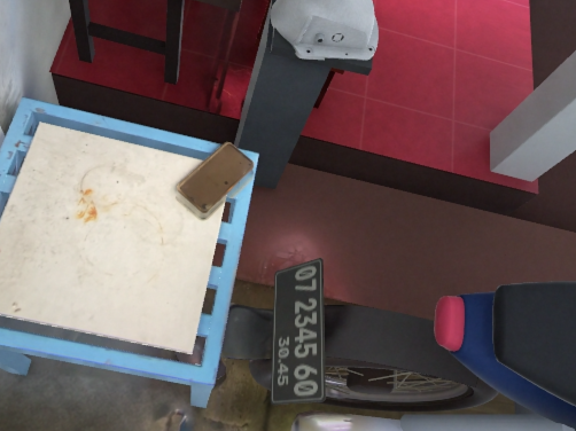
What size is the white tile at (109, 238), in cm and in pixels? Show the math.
Physical span ≈ 38.0 cm
Opposite edges: (2, 215), (212, 260)
Span in the image = √((212 - 2)² + (260 - 215)²) = 215 px
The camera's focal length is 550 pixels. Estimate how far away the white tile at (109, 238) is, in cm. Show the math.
Depth = focal length · physical span / span in the image = 550 · 38.0 / 215 = 97.2 cm
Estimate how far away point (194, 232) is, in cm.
104.0
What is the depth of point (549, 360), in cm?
74.4
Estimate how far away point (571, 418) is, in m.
0.843
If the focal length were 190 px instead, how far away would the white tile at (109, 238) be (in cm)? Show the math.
Depth = focal length · physical span / span in the image = 190 · 38.0 / 215 = 33.6 cm
